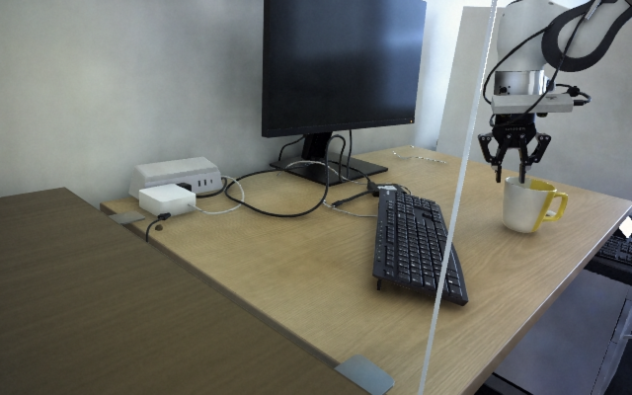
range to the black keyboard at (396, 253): 745 millimeters
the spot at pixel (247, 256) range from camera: 743 millimeters
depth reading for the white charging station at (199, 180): 1000 millimeters
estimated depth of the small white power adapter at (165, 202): 846 millimeters
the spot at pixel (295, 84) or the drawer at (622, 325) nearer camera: the spot at pixel (295, 84)
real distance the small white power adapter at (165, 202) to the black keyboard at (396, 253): 431 millimeters
